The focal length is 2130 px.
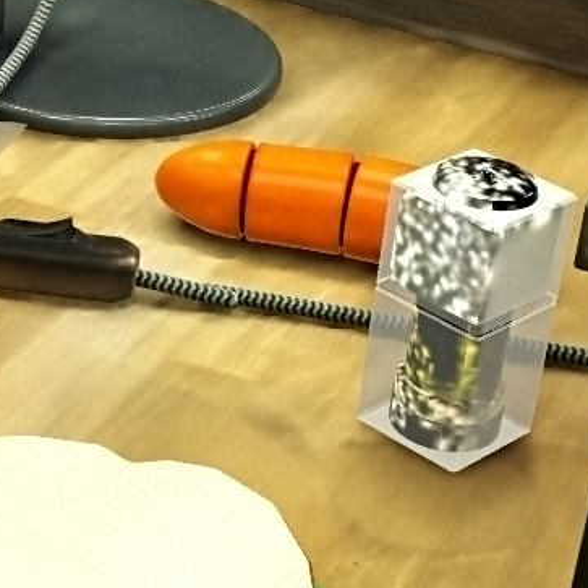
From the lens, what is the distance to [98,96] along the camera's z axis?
78.8cm

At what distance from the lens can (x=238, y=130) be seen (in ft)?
2.617

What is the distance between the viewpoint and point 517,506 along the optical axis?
0.595 meters

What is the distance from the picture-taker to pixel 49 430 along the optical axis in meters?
0.602

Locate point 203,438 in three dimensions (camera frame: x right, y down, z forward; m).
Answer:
(-0.026, 0.041, 0.607)

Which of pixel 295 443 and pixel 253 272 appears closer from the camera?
pixel 295 443

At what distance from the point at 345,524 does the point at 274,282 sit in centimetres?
13.6

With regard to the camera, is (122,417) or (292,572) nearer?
(292,572)

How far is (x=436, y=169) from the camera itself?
23.27 inches

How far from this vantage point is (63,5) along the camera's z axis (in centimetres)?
86.1

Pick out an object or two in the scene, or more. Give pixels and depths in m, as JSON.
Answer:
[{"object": "lamp cord switch", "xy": [112, 261], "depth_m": 0.661}, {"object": "small clear block", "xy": [472, 217], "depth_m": 0.573}]

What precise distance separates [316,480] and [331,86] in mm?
283

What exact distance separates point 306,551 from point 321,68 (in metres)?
0.335

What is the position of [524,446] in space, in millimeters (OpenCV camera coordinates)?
(67, 44, 623)

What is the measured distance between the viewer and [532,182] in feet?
1.932

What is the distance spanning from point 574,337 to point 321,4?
277mm

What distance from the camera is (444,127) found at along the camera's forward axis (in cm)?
82.2

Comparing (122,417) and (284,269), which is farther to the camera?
(284,269)
